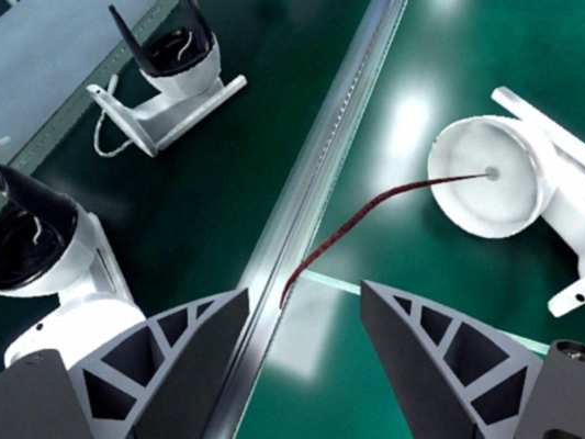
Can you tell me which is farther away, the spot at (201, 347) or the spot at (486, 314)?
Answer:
The spot at (486, 314)
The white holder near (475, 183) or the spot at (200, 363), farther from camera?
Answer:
The white holder near (475, 183)
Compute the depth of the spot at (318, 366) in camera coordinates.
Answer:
9.5 inches
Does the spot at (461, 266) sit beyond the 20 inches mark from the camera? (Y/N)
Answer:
N
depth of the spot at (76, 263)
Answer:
10.4 inches
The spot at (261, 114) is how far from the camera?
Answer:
15.4 inches
